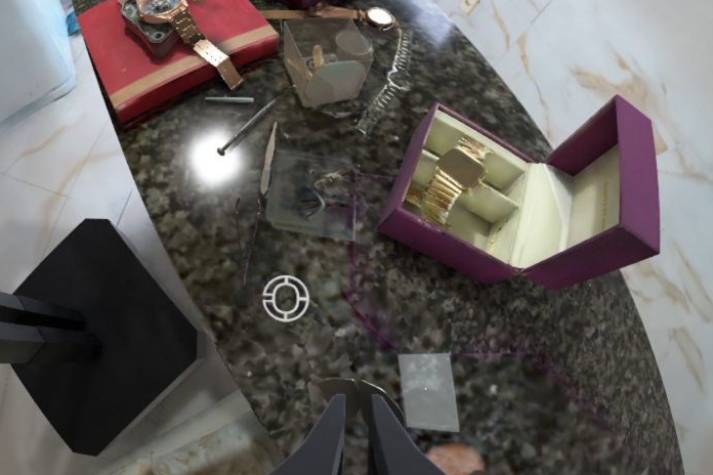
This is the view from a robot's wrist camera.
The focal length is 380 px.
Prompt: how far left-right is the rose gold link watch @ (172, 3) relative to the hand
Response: left by 6.4 in

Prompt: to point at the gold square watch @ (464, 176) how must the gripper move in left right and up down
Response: right by 3.0 in / up by 1.7 in

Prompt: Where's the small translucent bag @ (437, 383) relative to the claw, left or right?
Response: right

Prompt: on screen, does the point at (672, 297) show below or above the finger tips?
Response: above

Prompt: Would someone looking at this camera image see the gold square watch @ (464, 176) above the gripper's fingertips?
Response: yes

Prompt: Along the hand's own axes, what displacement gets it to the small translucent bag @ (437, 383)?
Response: right by 2.6 in / down by 4.3 in / forward by 5.6 in

